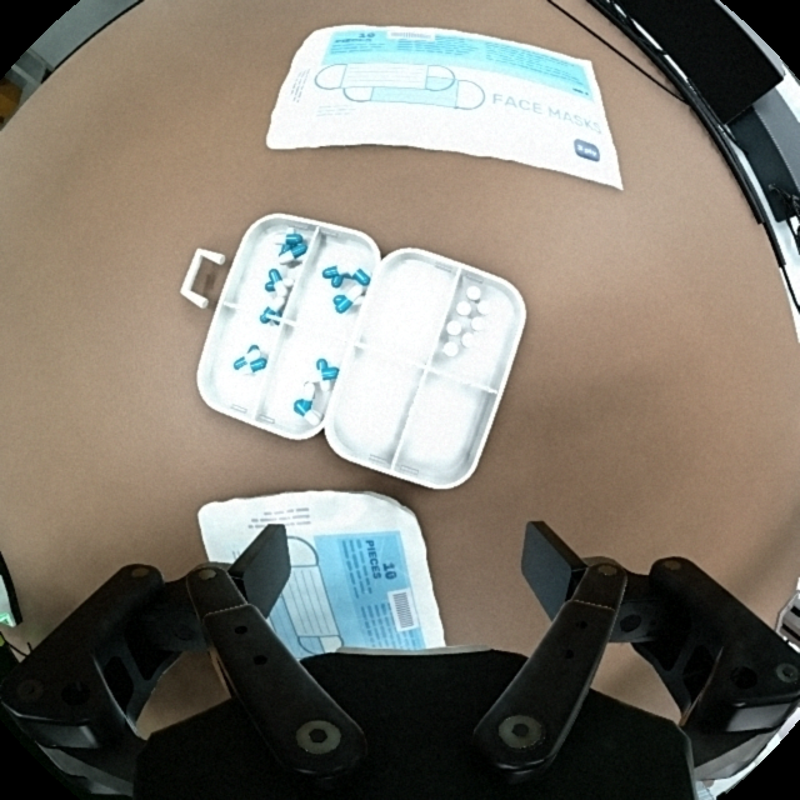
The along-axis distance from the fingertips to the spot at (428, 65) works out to 52 mm.
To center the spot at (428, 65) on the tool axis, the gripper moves 17 mm to the right and 283 mm up.
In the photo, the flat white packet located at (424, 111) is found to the right of the gripper.
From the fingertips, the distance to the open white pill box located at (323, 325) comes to 110 mm.
